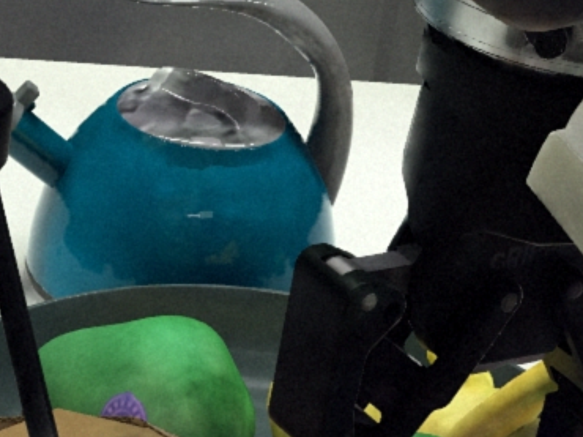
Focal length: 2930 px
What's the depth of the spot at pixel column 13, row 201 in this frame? 1.222 m
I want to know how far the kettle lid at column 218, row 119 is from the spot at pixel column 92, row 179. 0.054 m
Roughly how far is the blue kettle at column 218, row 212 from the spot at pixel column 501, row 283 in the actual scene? 0.270 m
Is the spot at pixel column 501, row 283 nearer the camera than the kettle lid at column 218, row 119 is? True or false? true
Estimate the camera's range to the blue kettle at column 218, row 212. 1.109 m
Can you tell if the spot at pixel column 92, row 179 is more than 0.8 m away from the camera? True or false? true
